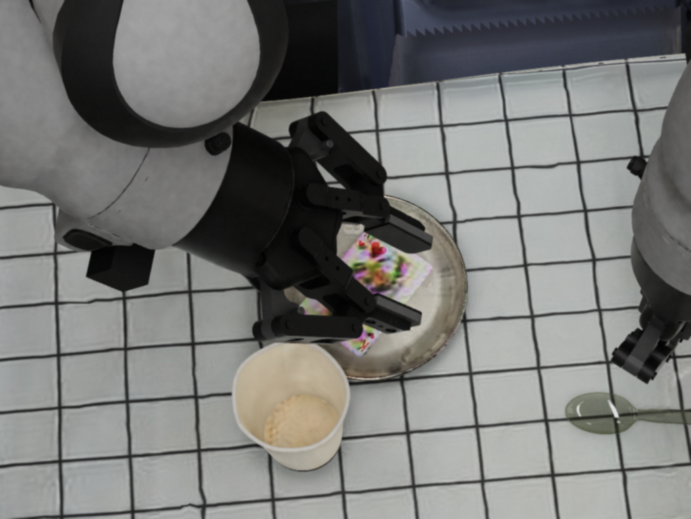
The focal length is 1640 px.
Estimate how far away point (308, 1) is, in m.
1.239
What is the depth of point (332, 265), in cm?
90.1
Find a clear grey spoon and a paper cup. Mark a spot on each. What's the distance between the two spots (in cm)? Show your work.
Clear grey spoon: at (614, 414), depth ≈ 111.6 cm
Paper cup: at (277, 399), depth ≈ 110.9 cm
Difference across the image ≈ 22.9 cm
Depth difference = 111.6 - 110.9 = 0.7 cm
Total distance = sqrt(difference across the image^2 + depth difference^2) = sqrt(22.9^2 + 0.7^2) = 22.9 cm
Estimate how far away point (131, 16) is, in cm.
67.1
